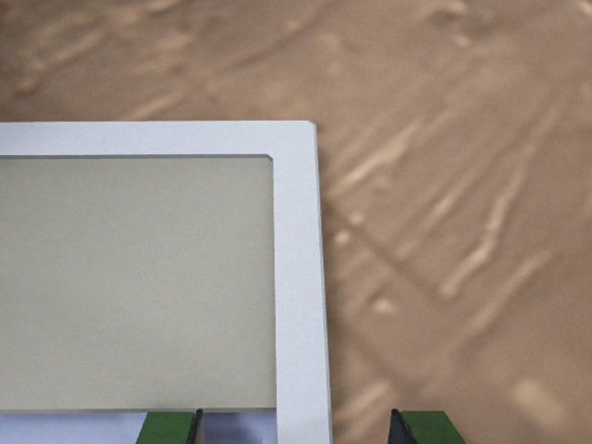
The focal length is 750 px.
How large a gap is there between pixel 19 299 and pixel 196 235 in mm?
34

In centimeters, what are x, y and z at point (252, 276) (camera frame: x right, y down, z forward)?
(-0.8, 1.0, 13.8)

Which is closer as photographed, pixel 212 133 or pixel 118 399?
pixel 118 399

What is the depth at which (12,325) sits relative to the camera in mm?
131

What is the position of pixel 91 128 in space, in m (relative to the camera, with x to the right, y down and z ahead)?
(-0.042, -0.019, 0.153)

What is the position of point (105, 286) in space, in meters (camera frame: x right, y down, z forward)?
(-0.035, 0.012, 0.136)

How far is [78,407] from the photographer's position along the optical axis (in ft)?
0.408

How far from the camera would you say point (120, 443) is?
13.3 centimetres

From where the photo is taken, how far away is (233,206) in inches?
5.75

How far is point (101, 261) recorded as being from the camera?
0.139 m

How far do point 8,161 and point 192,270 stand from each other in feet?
0.150

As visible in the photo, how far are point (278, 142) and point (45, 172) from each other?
47 mm

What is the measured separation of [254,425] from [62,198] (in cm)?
5.8

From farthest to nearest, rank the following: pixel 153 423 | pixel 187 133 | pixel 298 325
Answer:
pixel 187 133 → pixel 298 325 → pixel 153 423

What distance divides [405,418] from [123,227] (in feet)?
0.210

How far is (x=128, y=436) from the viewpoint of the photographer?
0.134 m

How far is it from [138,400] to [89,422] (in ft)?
0.053

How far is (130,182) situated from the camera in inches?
5.83

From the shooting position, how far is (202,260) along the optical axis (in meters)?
0.140

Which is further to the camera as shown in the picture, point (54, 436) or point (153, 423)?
point (54, 436)

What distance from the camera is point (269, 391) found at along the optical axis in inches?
5.00

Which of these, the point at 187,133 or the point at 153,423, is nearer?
the point at 153,423

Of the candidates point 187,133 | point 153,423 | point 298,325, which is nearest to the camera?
point 153,423
